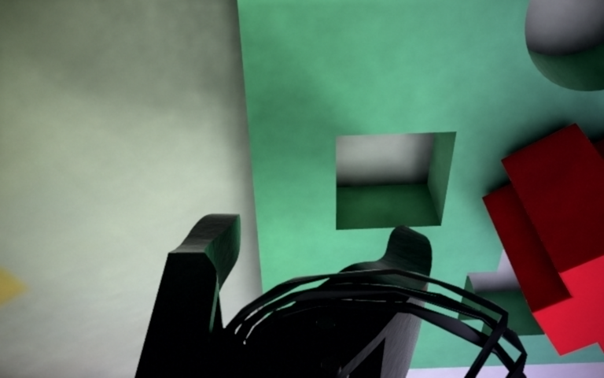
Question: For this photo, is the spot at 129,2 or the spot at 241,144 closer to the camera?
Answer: the spot at 129,2

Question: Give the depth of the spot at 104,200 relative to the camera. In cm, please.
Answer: 19.3 cm

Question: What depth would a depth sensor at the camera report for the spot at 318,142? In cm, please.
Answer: 15.5 cm

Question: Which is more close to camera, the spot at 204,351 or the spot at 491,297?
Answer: the spot at 204,351

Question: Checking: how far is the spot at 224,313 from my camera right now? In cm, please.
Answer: 22.8 cm

